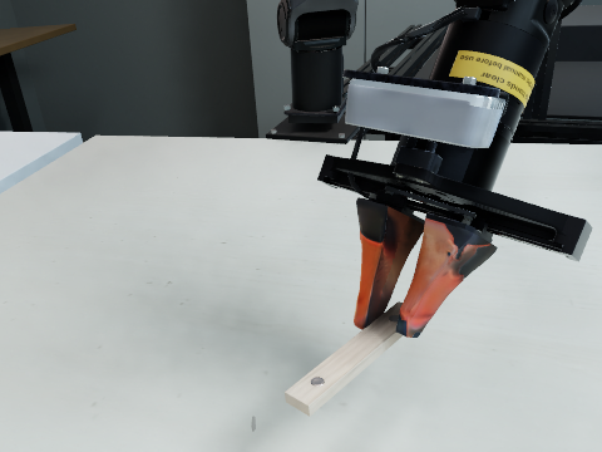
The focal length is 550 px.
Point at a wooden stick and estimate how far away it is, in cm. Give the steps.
Pixel: (361, 349)
Edges: (340, 347), (360, 372)
Size in pixels = √((360 - 340)² + (372 - 347)²) = 32 px
Actual size ≈ 1.9 cm
Depth = focal length × actual size / size in pixels = 550 × 1.9 / 32 = 32.7 cm
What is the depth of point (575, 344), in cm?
37.9
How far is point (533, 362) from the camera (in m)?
0.368
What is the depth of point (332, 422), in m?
0.340
